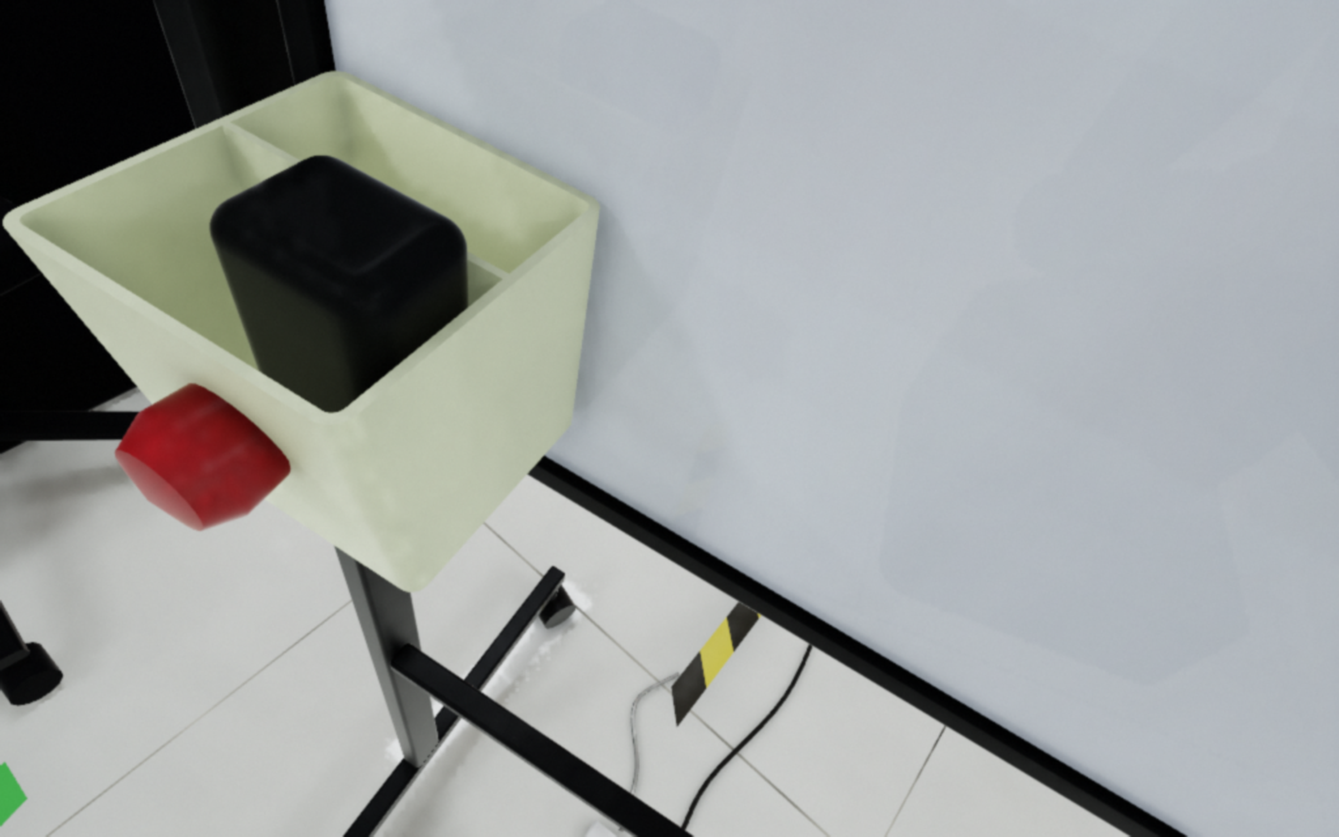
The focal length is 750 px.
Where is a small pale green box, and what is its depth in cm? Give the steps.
Position in the image: (527, 281)
Opposite edges: (117, 447), (598, 214)
Apparent span = sqrt((598 - 117)^2 + (447 - 214)^2) = 534 px
Real span ≈ 12.8 cm
Depth = focal length * real span / apparent span = 750 * 12.8 / 534 = 18.0 cm
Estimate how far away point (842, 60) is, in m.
0.16
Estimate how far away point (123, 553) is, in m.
1.11
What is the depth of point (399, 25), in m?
0.21
